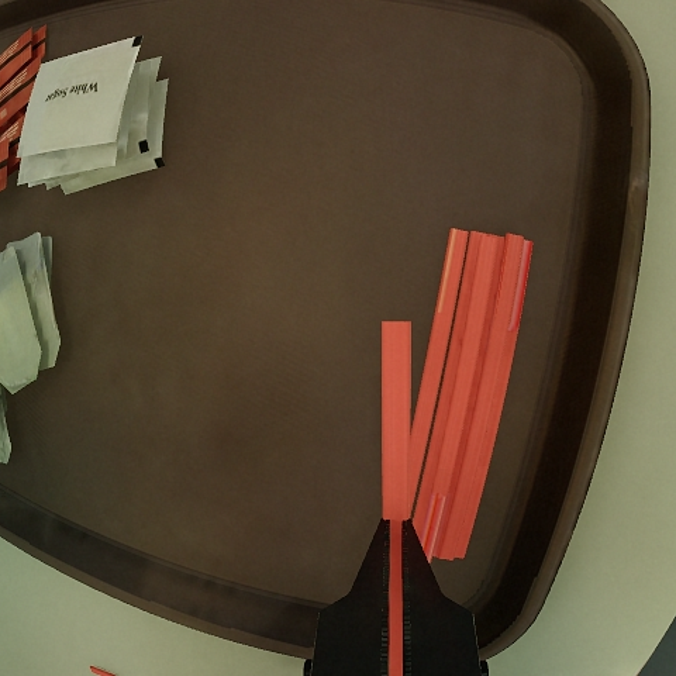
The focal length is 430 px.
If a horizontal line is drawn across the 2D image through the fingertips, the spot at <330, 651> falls below it.
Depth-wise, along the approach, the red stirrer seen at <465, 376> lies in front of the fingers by 5.4 cm.
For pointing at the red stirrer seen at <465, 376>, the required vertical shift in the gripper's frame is up.
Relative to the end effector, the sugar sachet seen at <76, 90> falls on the left.
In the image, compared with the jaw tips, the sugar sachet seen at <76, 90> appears higher.
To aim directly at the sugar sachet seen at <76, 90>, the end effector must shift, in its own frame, up.
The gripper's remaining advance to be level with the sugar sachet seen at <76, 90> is 5.8 cm.
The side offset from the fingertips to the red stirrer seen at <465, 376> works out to 2.5 cm right.
